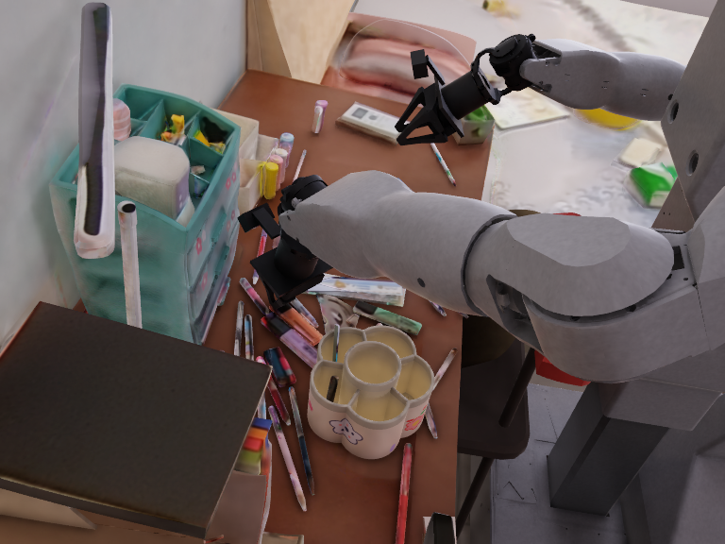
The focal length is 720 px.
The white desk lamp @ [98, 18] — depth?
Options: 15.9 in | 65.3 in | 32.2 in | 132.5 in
32.2 in
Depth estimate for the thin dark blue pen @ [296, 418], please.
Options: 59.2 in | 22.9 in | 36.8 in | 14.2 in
36.8 in
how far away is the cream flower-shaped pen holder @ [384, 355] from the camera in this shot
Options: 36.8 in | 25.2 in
36.8 in
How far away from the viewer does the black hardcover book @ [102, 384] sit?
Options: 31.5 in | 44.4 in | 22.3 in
22.3 in
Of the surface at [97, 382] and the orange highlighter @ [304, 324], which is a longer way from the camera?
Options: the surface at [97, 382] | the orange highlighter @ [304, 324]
the orange highlighter @ [304, 324]
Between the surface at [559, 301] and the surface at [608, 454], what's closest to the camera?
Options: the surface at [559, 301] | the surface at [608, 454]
the surface at [559, 301]
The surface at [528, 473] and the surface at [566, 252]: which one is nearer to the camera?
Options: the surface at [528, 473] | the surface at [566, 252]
the surface at [566, 252]
